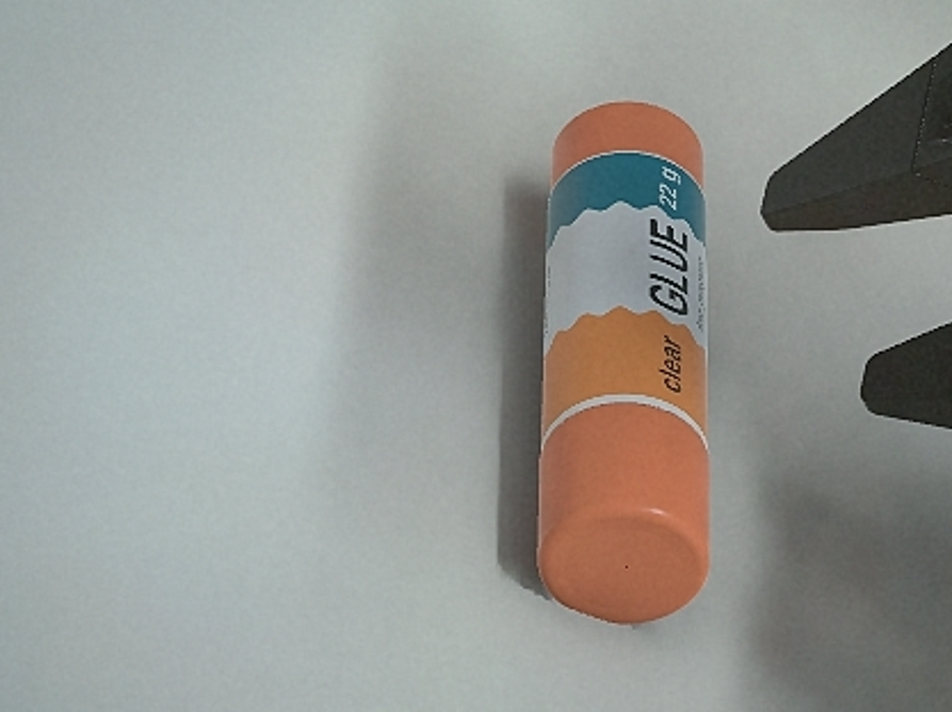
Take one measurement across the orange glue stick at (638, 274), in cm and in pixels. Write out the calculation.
Actual size ≈ 2.8 cm
Edges: (546, 274), (707, 274)
Apparent size = 707 − 546 = 161 px
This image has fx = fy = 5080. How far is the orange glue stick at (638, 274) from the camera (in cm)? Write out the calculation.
Distance = focal length × actual size ÷ apparent size = 5080 × 2.8 ÷ 161 = 88.3 cm
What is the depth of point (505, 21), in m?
0.951
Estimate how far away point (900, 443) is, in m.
0.917
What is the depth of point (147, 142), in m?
0.880
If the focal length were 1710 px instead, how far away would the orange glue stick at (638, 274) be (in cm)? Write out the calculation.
Distance = focal length × actual size ÷ apparent size = 1710 × 2.8 ÷ 161 = 29.7 cm
